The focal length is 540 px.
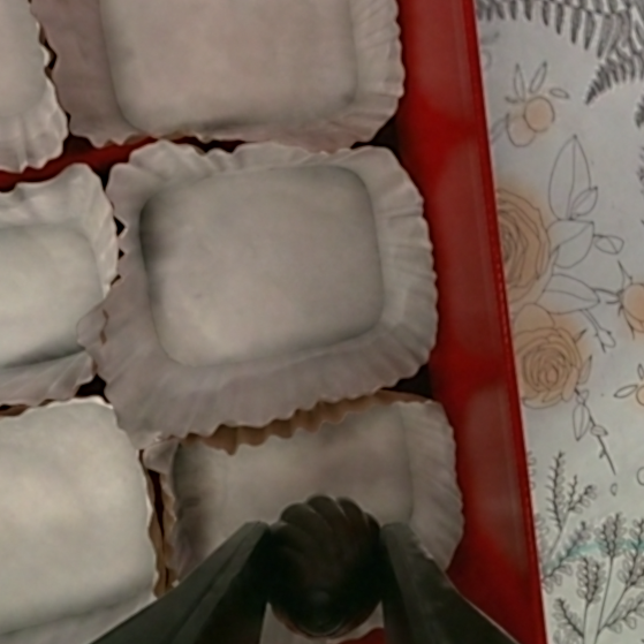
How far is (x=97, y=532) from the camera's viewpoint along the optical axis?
0.162m

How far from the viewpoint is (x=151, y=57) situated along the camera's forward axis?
0.142 metres

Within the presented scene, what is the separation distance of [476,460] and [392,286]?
0.052 m

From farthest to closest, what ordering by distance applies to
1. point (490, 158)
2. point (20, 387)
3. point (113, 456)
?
point (113, 456) > point (20, 387) > point (490, 158)

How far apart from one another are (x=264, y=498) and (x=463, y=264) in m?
0.092

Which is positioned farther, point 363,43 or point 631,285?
point 631,285

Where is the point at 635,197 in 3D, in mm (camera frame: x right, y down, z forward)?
(101, -41, 167)

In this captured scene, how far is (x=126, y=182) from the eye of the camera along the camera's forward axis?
0.134 metres

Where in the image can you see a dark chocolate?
(323,578)

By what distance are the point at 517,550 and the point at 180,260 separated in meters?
0.109

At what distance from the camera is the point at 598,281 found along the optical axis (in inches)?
6.69

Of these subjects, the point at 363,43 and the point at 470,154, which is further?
the point at 363,43

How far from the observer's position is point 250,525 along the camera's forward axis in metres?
0.120

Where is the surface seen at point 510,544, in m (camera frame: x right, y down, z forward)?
(0.043, 0.049, 0.124)

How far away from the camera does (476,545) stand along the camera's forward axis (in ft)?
0.494

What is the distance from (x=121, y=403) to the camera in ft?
0.462

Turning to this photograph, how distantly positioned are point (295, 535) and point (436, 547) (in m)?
0.060

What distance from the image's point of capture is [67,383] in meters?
0.135
